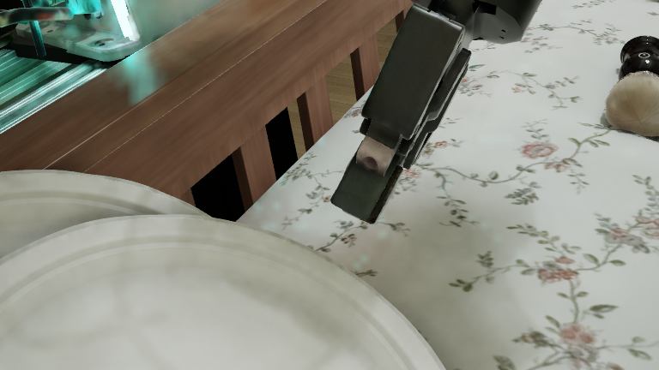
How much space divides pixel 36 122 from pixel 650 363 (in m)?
0.38

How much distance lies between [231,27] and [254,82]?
0.07m

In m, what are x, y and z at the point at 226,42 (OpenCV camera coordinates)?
(-0.071, -0.099, 0.562)

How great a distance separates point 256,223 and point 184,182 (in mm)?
60

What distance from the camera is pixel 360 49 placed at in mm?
787

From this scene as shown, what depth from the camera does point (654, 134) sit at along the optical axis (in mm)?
626

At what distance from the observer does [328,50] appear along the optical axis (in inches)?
28.85

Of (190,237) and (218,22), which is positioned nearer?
(190,237)

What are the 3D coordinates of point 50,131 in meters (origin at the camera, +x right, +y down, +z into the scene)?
(-0.164, -0.031, 0.477)

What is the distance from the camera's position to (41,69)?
0.75 meters

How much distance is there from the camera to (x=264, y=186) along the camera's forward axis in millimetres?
680

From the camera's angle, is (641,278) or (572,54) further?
(572,54)

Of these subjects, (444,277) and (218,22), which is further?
(218,22)

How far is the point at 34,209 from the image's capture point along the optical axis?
0.42 m

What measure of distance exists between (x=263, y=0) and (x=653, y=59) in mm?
314

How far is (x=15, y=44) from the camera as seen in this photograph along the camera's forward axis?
0.71m

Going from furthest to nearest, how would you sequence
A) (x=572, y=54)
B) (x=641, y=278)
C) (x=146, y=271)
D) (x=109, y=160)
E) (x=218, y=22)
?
(x=572, y=54), (x=218, y=22), (x=109, y=160), (x=641, y=278), (x=146, y=271)

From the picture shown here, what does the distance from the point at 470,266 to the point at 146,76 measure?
24.1 centimetres

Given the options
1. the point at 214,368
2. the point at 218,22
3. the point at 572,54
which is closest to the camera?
the point at 214,368

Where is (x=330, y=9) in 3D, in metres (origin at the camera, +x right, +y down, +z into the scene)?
(0.001, -0.156, 0.726)

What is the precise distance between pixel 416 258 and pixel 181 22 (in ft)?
0.93

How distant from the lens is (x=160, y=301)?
1.305 ft

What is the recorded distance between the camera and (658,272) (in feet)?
1.59
